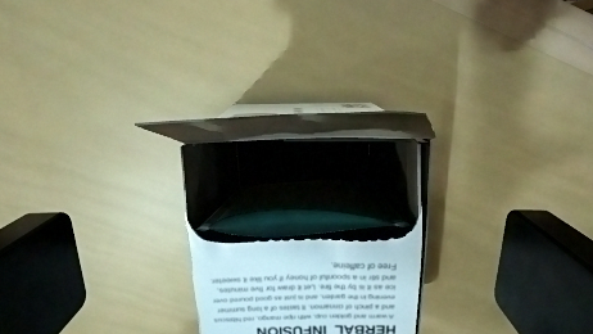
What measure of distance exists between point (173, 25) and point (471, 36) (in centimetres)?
14.0

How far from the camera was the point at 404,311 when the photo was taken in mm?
111

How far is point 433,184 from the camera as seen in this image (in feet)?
0.635

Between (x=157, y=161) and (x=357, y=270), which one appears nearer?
(x=357, y=270)

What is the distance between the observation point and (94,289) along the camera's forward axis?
215 millimetres

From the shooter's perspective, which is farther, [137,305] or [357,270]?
[137,305]

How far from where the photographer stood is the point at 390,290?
109 millimetres

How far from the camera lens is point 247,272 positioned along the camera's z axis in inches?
4.33

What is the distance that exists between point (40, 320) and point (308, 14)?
5.98 inches

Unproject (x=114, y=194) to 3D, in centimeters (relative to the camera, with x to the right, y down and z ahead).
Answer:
(-9.5, 1.5, 19.8)

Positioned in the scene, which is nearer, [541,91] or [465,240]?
[541,91]

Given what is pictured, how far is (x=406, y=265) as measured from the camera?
10.6cm

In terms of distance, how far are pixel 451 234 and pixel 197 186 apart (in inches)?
5.85

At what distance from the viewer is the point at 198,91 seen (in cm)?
18.2

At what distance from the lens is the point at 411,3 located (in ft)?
0.554

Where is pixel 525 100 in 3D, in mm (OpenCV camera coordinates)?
(114, -33, 180)

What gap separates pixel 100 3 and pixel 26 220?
13.9 cm

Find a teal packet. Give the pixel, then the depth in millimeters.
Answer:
(275, 208), 111 millimeters
